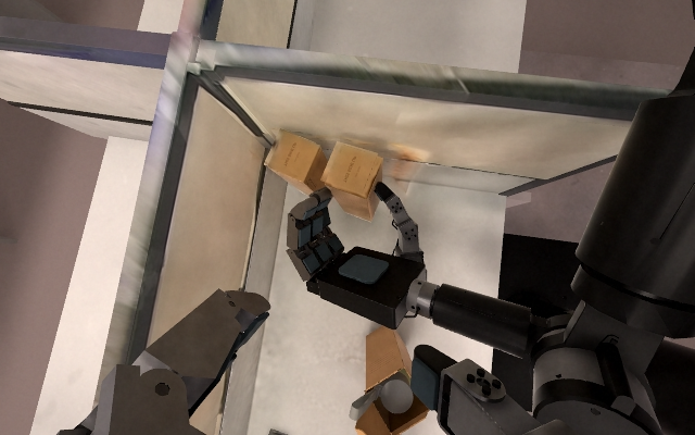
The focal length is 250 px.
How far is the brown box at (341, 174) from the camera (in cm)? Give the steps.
True size ~ 7.4 cm
Opposite edges: (324, 168), (374, 187)
Size in pixels = sqrt((374 - 324)**2 + (187 - 168)**2) = 53 px
Depth = focal length * true size / size in pixels = 250 * 7.4 / 53 = 34.9 cm
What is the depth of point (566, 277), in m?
0.856
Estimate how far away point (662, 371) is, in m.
0.413
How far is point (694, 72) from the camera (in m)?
0.138
